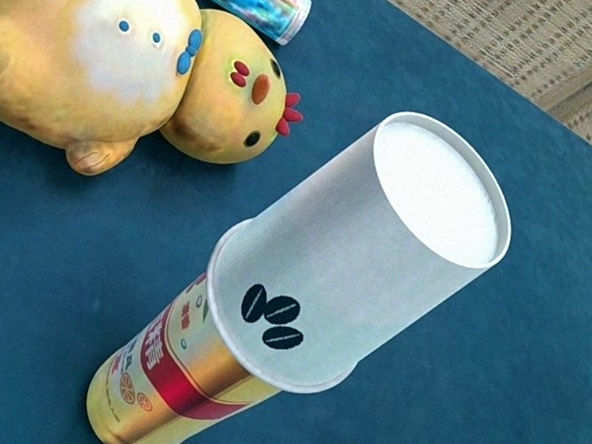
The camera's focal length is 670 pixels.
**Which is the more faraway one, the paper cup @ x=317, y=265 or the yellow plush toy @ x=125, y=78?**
the yellow plush toy

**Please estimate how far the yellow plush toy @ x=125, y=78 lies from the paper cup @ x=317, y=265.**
20 centimeters

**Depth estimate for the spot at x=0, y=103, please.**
32 centimeters

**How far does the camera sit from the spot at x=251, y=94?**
40 centimeters

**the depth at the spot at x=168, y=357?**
27 centimeters

